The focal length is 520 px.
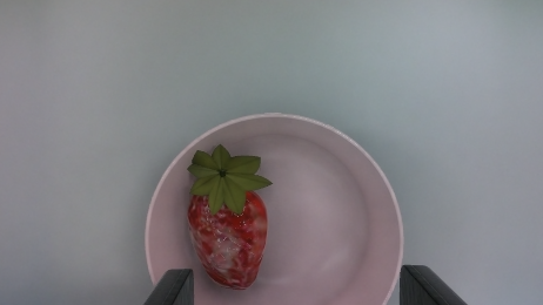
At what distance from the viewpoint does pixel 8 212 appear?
0.289m

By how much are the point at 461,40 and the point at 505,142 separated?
60mm

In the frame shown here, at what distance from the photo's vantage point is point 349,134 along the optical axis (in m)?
0.282

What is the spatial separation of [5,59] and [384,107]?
20.6 cm

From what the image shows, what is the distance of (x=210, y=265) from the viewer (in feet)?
0.856

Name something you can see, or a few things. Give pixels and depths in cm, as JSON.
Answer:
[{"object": "red strawberry", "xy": [234, 258], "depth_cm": 25.8}]

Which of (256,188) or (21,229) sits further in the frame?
(21,229)

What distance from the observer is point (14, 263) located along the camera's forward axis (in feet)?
0.955

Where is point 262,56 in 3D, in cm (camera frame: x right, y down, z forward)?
(-0.5, -5.1, 28.0)

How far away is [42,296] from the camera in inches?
11.50

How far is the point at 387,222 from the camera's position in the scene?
248 millimetres

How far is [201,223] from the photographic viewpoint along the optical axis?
256mm

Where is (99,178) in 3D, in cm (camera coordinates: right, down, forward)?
(-9.4, 1.4, 28.7)

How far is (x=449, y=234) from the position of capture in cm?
28.5

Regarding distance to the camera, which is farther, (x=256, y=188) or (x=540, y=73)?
(x=540, y=73)

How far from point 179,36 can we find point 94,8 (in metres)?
0.047

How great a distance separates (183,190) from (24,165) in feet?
0.311
